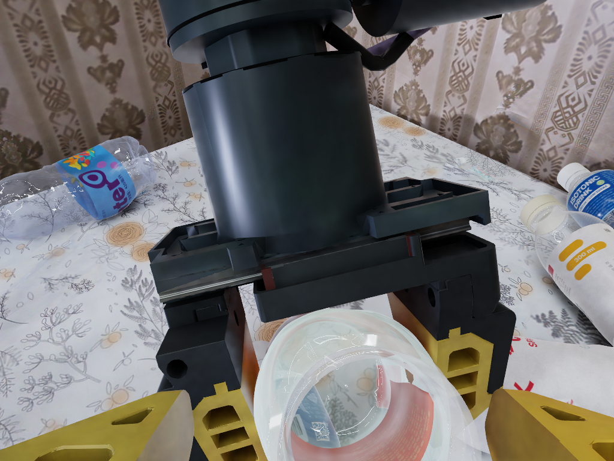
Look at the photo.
From the lens, the surface at (x=556, y=99) is about 20.1 inches away.
From the lens, the large plastic bottle @ (x=23, y=211) is about 17.3 inches away.
From the lens, the surface at (x=127, y=296) is about 16.3 inches away.
From the lens, the surface at (x=274, y=22) is about 4.8 inches away.
From the lens, the surface at (x=310, y=68) is about 4.7 inches away.
From the lens, the surface at (x=514, y=382) is about 11.5 inches away.
The depth at the surface at (x=204, y=448) is 5.7 inches.
The z-distance from the camera to the surface at (x=607, y=89) is 18.4 inches.
